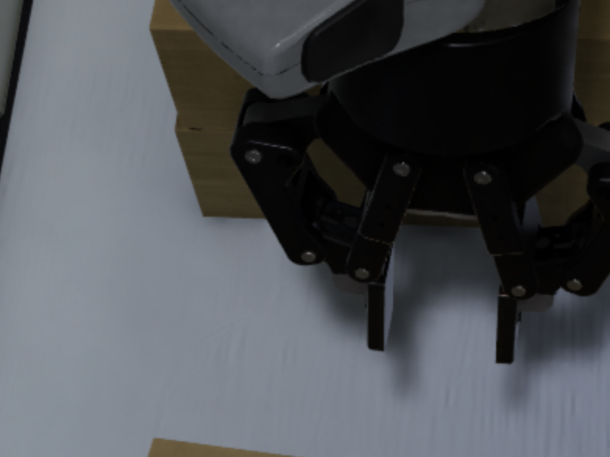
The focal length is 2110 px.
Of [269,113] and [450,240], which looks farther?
[450,240]

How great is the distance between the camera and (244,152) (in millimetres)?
669

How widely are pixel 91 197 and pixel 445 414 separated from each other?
20.4cm

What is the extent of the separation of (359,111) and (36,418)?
383 millimetres

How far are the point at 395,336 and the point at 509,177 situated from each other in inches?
12.51

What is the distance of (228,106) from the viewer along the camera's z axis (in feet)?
2.991

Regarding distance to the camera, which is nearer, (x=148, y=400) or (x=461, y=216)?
(x=461, y=216)

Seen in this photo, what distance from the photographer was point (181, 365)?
0.970m

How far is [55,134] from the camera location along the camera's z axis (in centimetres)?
103.4

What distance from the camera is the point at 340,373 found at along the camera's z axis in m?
0.963

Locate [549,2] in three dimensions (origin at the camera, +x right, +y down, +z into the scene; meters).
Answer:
(0.067, -0.062, 0.579)

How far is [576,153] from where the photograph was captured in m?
0.651

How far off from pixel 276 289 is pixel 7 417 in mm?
138

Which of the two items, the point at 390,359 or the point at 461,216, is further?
the point at 390,359

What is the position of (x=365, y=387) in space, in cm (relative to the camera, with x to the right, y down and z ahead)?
(2.8, 7.2, 95.9)

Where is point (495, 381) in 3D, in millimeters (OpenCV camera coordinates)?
(87, 69, 957)

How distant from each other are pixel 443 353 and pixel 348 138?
0.320 m

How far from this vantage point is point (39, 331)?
98.3 centimetres

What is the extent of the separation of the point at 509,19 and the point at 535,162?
8.7cm

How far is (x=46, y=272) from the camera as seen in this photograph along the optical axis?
0.998 m

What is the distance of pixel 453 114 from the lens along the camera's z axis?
60.9 cm
